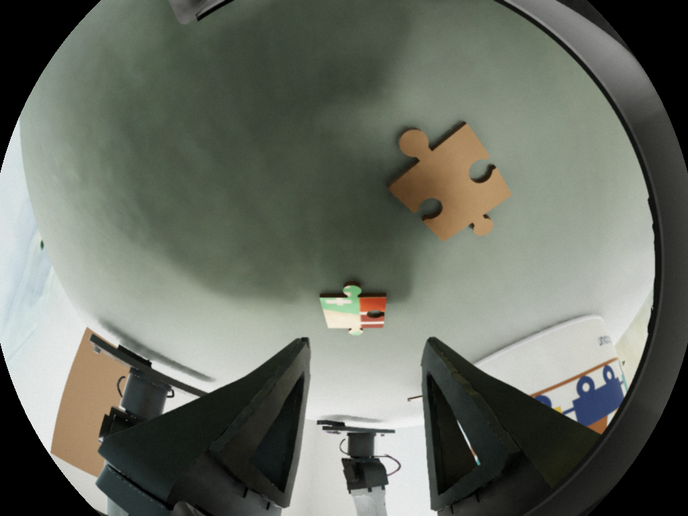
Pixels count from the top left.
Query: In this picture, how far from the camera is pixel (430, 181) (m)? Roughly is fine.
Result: 0.07
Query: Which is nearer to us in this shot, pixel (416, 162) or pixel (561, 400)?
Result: pixel (416, 162)
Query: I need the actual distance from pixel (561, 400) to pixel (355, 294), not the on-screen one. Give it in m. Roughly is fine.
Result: 0.17
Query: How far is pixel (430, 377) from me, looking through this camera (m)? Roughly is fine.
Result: 0.08
